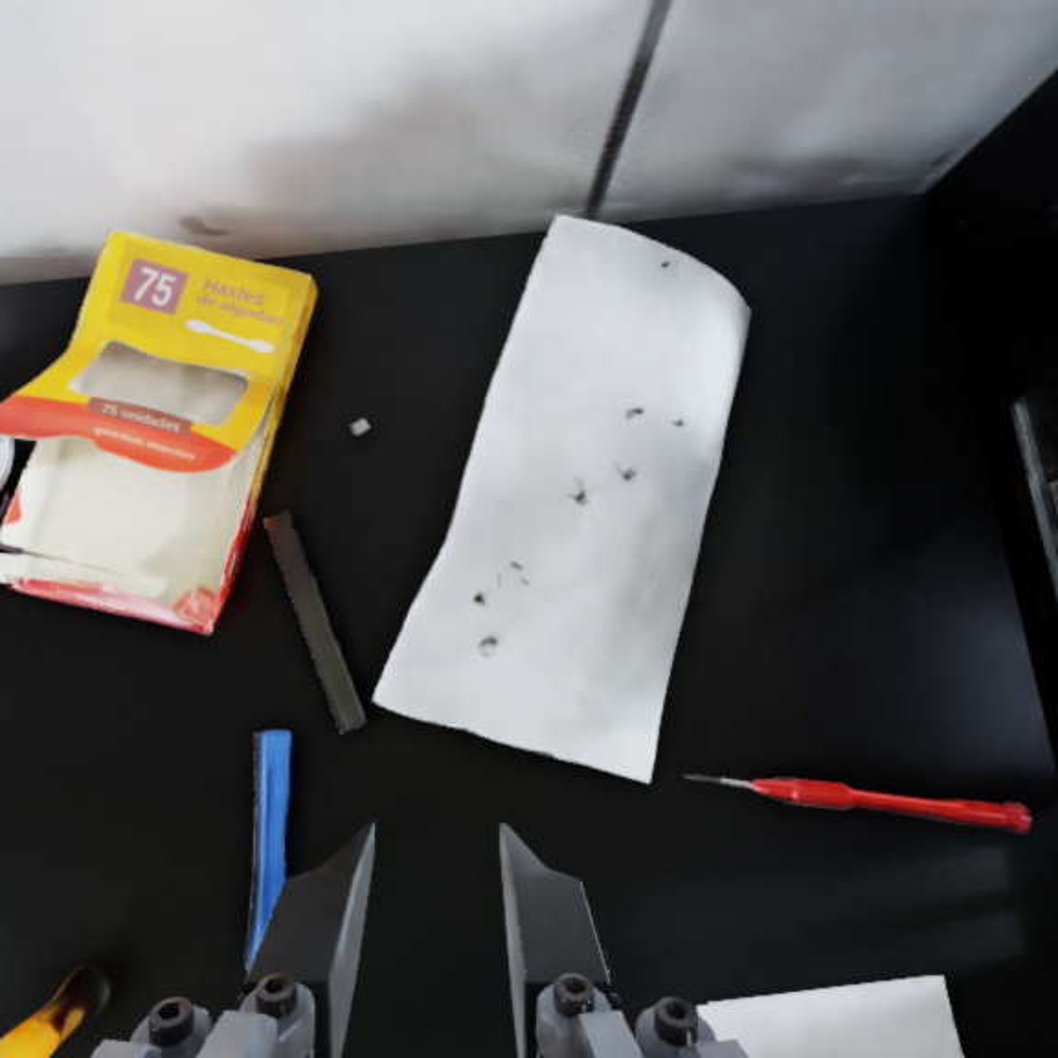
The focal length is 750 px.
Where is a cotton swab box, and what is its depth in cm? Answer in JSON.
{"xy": [197, 327], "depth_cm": 29.2}
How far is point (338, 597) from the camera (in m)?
0.292
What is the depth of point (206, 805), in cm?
28.0
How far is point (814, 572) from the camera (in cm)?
29.4
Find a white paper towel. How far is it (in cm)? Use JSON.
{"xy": [619, 496], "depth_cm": 27.4}
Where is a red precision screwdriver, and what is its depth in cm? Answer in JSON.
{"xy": [807, 790], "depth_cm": 27.2}
